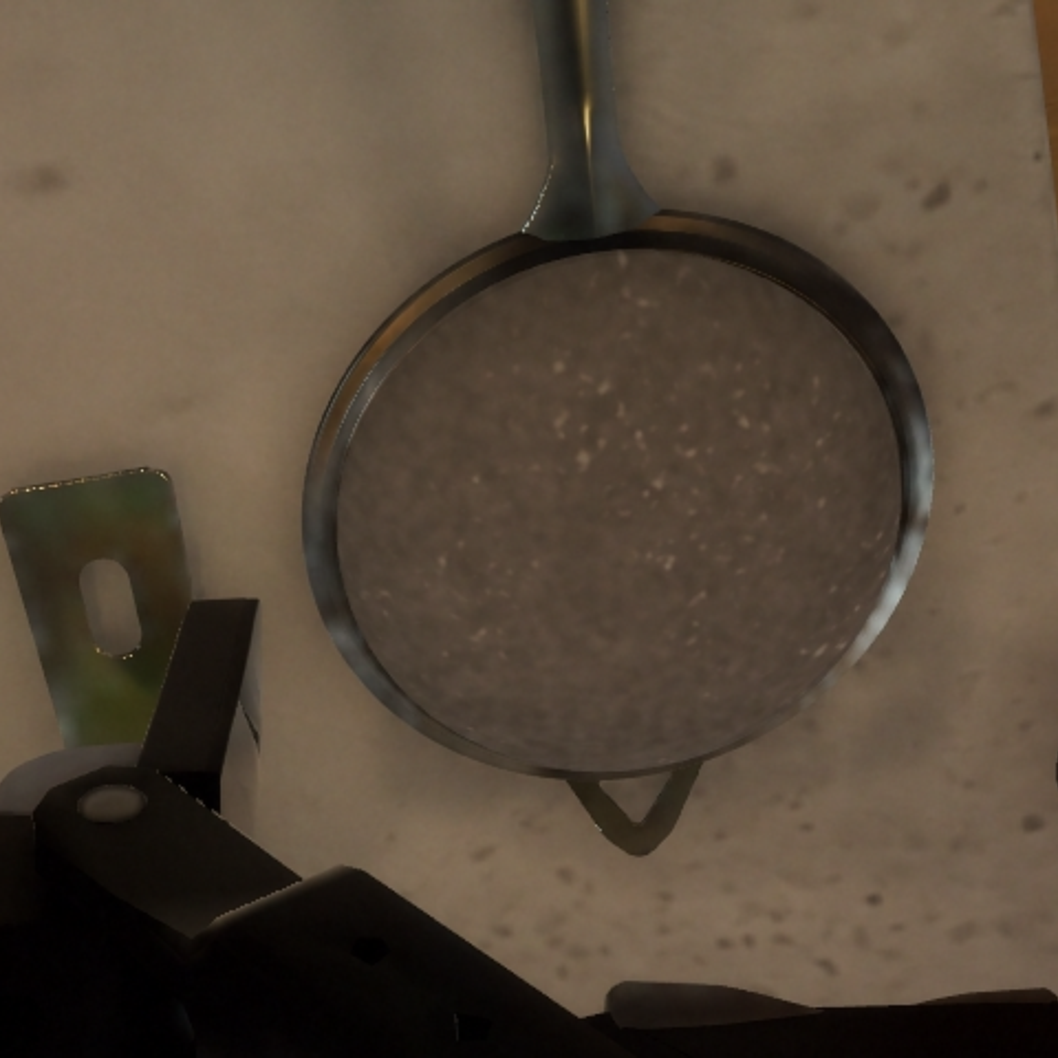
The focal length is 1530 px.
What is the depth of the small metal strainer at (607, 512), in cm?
18.6
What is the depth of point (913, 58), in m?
0.172
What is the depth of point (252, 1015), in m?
0.092
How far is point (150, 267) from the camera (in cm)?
17.9
